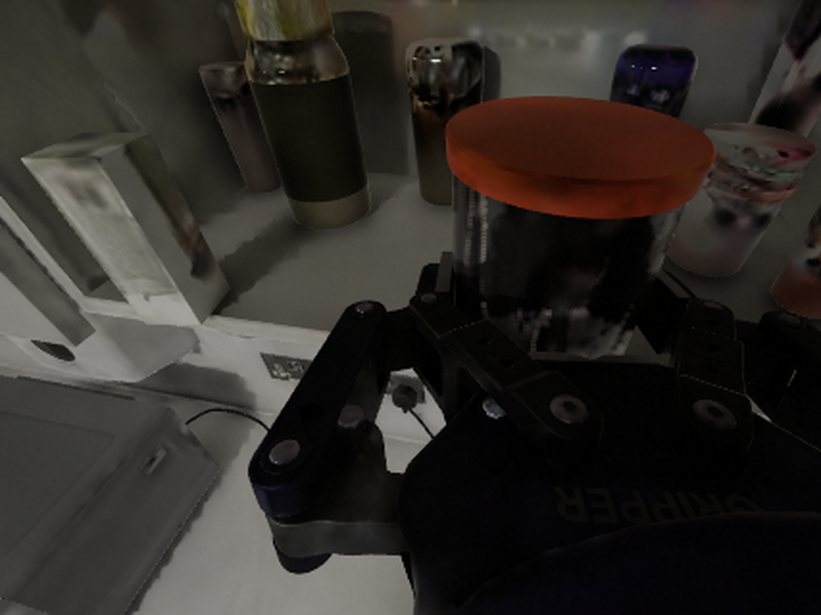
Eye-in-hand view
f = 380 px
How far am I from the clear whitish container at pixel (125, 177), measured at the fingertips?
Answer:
8.5 inches
